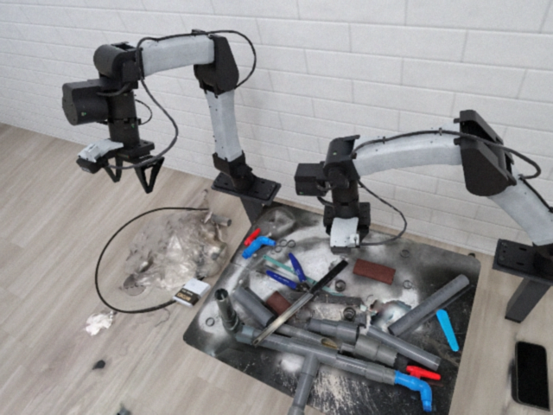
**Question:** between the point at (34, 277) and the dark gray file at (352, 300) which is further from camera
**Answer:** My answer is the point at (34, 277).

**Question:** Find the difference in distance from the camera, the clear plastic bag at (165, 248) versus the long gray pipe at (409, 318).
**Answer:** The clear plastic bag at (165, 248) is 57 cm farther back.

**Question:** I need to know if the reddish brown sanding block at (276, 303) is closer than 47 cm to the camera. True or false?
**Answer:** False.

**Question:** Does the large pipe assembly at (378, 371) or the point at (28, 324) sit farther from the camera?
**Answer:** It's the point at (28, 324).

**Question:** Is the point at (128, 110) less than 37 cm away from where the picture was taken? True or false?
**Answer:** False.

